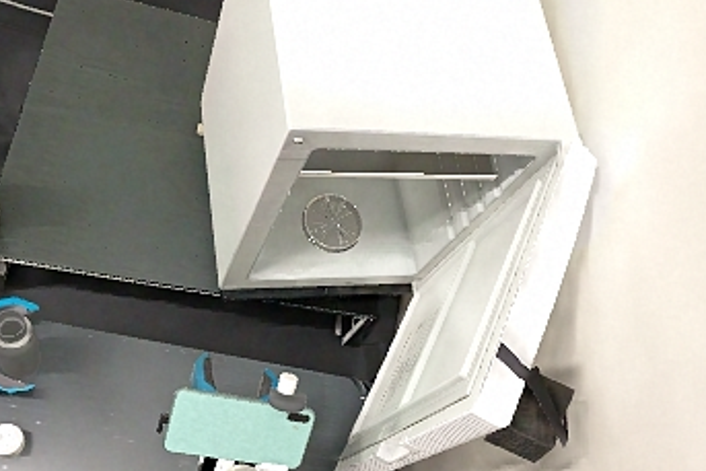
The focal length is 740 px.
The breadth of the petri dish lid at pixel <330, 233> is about 92 mm.
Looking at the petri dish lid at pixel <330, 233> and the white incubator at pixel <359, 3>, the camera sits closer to the white incubator.
